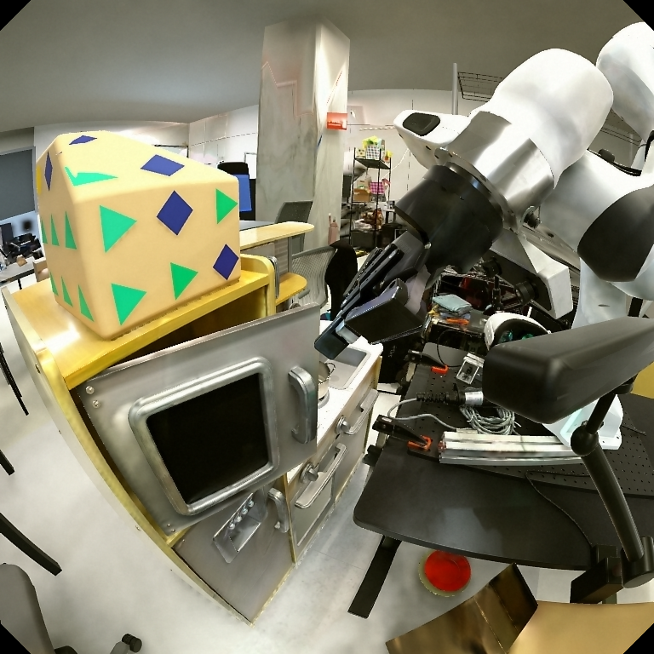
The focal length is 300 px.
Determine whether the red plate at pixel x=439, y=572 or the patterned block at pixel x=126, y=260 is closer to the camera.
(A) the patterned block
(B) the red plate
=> (A) the patterned block
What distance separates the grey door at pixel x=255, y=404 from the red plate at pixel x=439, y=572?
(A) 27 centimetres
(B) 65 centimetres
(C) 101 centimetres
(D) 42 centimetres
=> (C) 101 centimetres
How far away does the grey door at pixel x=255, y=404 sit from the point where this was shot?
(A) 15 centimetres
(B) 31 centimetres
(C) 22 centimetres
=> (B) 31 centimetres
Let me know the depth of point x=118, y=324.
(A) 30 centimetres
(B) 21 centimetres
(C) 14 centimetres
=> (B) 21 centimetres
